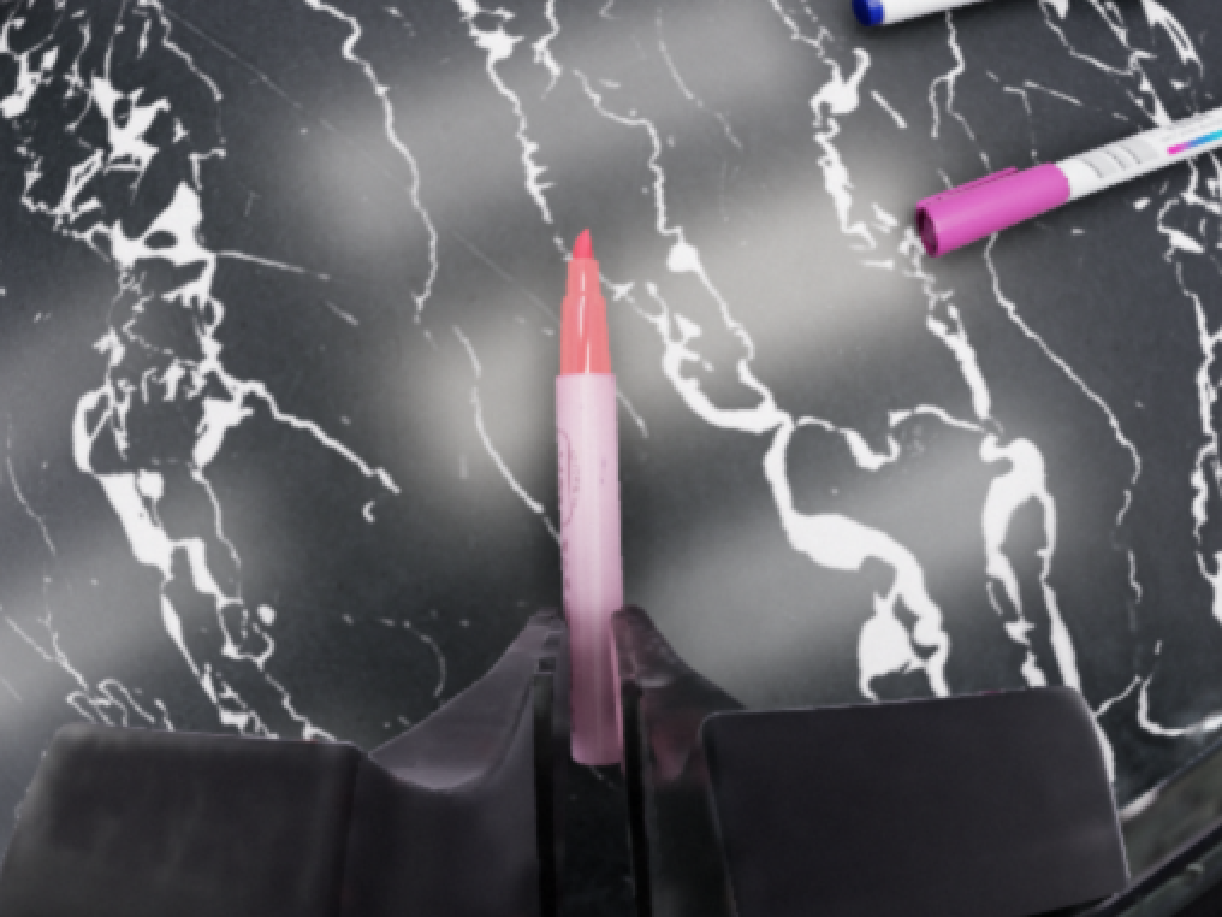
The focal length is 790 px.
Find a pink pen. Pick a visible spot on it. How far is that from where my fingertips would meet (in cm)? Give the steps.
Where the fingertips would meet: at (592, 596), depth: about 14.3 cm
Pink pen: at (592, 655), depth: about 14.2 cm
Forward = object depth - fingertip depth = 14.2 - 14.3 = -0.1 cm
Right of the fingertips: about 0.0 cm
Down from the fingertips: about 1.1 cm
Straight-line distance = sqrt(forward^2 + right^2 + down^2) = sqrt((-0.1)^2 + 0.0^2 + 1.1^2) = 1.1 cm
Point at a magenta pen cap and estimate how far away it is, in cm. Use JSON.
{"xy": [941, 234], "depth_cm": 15.6}
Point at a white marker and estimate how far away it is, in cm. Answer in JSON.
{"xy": [896, 6], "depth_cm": 15.4}
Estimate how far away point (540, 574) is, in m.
0.17
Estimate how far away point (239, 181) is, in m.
0.16
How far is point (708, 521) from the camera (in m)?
0.17
